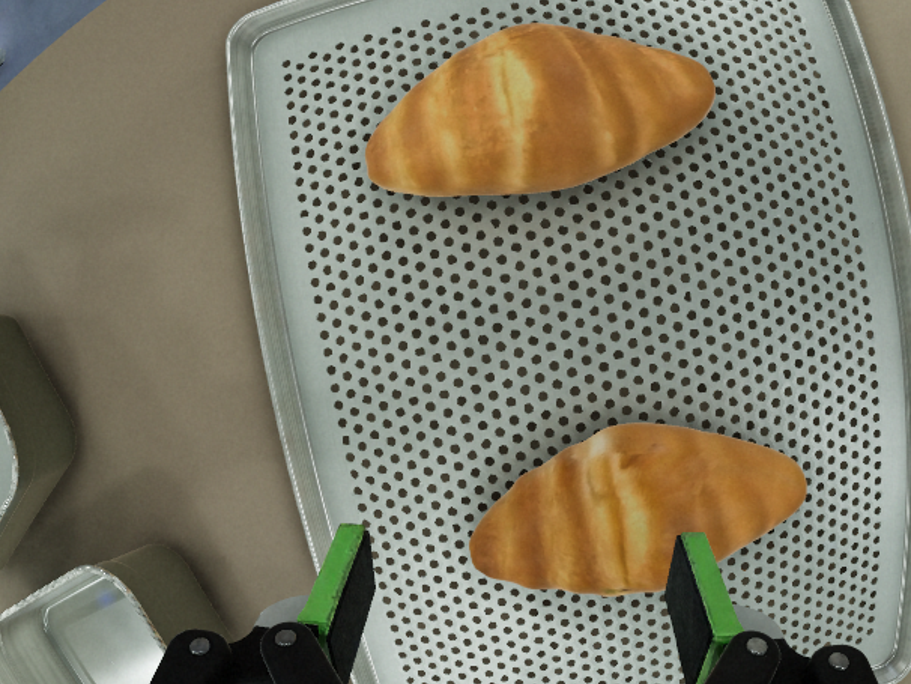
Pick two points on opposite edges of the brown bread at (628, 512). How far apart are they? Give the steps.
Real size ≈ 12.1 cm
Edge pixels: (500, 580), (757, 444)
Size in pixels = √((757 − 500)² + (580 − 444)²) = 291 px
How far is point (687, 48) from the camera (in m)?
0.211
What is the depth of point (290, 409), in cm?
24.5
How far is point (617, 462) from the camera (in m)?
0.209
